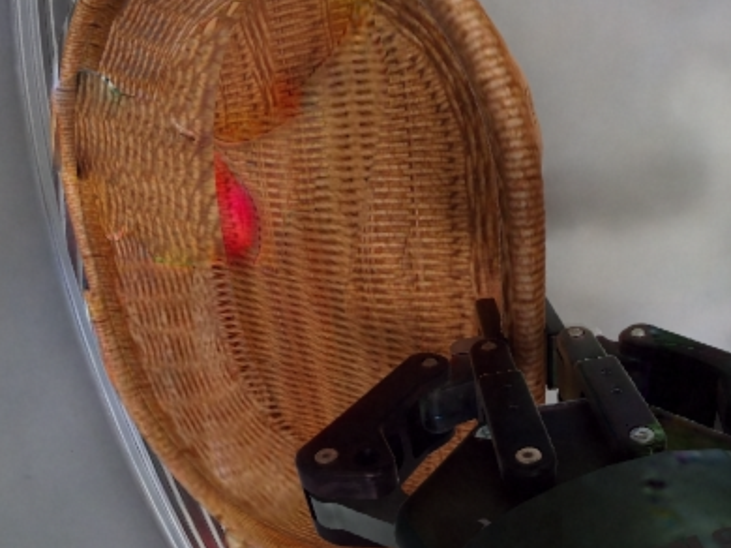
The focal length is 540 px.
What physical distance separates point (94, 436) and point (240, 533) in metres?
0.34

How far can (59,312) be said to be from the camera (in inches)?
20.65

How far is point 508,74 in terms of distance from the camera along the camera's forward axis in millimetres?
140

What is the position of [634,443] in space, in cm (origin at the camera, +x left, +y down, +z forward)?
(-5.5, 3.7, 9.9)

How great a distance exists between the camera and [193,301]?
0.33 meters

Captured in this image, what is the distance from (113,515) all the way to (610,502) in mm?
680

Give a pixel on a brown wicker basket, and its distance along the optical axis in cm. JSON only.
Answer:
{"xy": [293, 134], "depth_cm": 26.3}

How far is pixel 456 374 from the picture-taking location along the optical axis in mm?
158

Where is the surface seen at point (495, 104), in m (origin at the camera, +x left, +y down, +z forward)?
(-0.036, -0.047, 0.141)

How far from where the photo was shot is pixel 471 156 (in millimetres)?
219

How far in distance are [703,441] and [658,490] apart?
0.175 feet

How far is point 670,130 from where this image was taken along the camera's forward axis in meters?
0.19

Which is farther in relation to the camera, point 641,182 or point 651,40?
point 641,182

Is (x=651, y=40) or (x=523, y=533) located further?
(x=651, y=40)

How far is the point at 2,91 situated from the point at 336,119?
0.42 meters

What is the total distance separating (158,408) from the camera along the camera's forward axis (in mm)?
346

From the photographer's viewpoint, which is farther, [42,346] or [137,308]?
[42,346]

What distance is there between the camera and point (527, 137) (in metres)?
0.14
